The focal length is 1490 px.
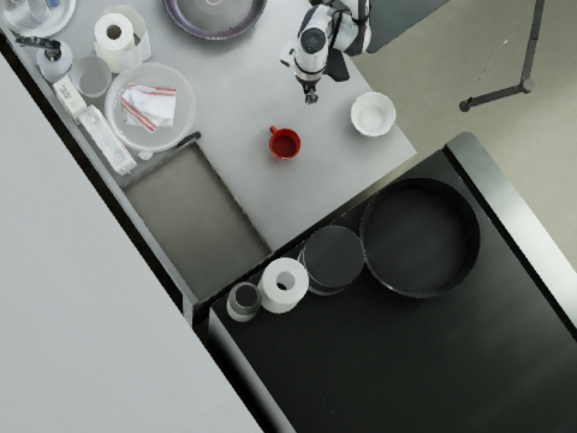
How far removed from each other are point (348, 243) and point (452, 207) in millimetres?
387

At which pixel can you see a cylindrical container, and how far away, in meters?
(341, 264), 3.212 meters

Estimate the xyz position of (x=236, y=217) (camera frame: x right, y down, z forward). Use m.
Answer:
(-0.151, 0.002, 4.316)

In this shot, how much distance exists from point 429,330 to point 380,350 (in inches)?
4.89

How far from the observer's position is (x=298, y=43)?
12.939 ft

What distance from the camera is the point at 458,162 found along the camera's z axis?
11.556 feet

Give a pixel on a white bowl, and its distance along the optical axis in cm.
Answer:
[380,119], 438.3 cm

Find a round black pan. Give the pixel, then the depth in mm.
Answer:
[420,253], 3480 mm

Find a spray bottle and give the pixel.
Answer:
(57, 55)

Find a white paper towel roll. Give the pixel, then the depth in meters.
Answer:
(122, 30), 4.090 meters

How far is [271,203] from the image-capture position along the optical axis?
14.217 feet

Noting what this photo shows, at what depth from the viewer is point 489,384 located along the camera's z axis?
11.330ft

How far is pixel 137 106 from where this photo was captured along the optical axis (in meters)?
4.255

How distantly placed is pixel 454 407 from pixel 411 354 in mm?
156

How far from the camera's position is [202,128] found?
4351 mm

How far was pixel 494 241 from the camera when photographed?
349.8 centimetres

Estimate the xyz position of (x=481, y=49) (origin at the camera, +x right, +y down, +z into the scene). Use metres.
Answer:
(0.694, -0.599, 5.389)

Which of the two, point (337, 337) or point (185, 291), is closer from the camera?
point (337, 337)

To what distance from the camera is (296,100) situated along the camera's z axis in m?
4.381

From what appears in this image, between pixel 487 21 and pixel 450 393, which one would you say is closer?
pixel 450 393

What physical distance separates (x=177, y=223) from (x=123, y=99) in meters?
0.387

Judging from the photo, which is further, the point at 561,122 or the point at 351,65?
the point at 561,122
